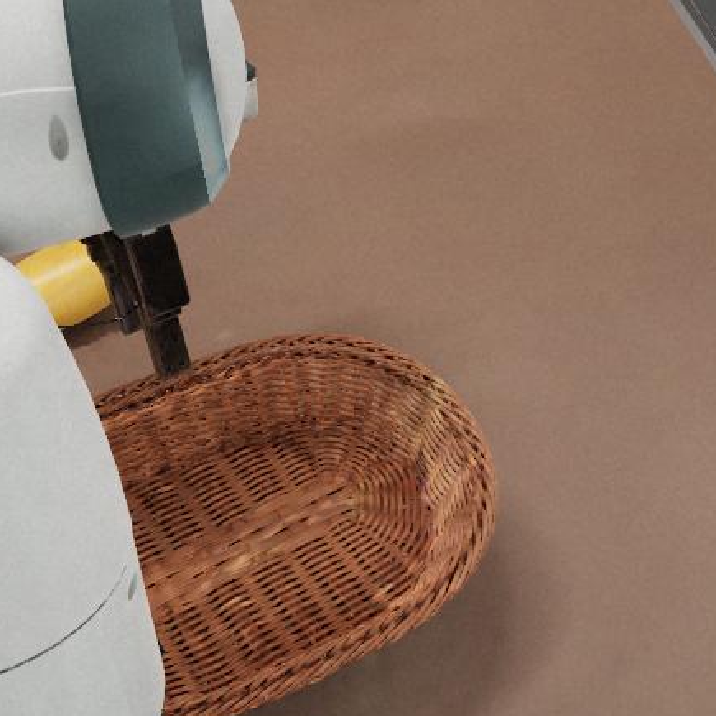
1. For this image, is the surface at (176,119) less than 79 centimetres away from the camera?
Yes
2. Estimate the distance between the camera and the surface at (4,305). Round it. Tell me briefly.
49 centimetres, roughly.
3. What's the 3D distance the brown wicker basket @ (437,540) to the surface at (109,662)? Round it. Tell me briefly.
61 centimetres or so.
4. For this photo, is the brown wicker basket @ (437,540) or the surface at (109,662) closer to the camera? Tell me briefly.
The surface at (109,662) is closer to the camera.
